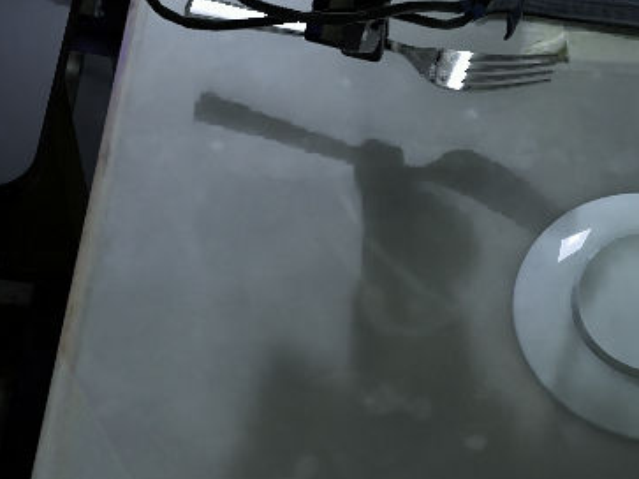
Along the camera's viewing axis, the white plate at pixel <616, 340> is 93.5 cm out.
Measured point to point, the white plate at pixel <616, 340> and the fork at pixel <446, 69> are 16.8 cm apart.
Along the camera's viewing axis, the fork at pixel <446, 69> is 98.5 cm out.
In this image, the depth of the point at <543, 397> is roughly 93.6 cm.
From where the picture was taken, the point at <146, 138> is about 100.8 cm away.
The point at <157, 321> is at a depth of 95.5 cm.
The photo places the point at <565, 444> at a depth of 92.4 cm.
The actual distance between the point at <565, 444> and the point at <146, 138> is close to 27.6 cm.
